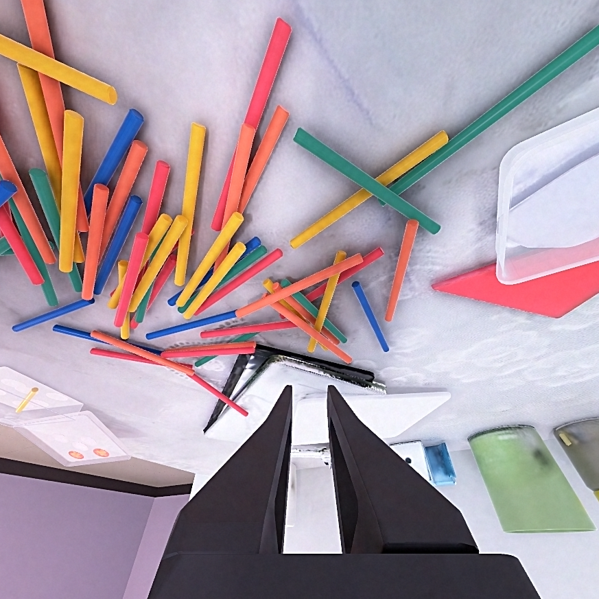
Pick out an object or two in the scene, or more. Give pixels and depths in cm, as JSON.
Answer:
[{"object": "green cup", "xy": [523, 499], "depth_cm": 26.1}, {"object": "green stick", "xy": [437, 159], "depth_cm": 10.2}, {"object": "orange stick", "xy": [410, 234], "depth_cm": 11.5}]

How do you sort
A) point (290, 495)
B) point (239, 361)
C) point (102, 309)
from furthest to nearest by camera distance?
point (290, 495), point (239, 361), point (102, 309)

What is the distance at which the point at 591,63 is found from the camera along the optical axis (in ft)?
0.29

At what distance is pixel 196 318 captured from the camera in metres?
0.17

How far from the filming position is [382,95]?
0.307 feet

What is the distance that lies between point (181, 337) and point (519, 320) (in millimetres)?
242

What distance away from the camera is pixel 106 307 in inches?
6.63

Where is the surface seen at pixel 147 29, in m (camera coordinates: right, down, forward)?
(-0.046, -0.082, 0.084)

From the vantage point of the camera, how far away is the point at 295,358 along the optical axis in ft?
0.66

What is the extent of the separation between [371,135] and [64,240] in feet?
0.45

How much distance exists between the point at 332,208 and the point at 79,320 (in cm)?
18.6

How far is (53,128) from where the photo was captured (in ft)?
0.31

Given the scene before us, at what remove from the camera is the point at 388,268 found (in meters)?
0.14

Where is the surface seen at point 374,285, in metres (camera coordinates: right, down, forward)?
(0.045, -0.007, 0.154)

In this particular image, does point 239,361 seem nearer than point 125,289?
No

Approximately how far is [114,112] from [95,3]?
2.6 centimetres

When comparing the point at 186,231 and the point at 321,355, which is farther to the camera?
the point at 321,355

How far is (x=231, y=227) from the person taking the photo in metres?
0.11
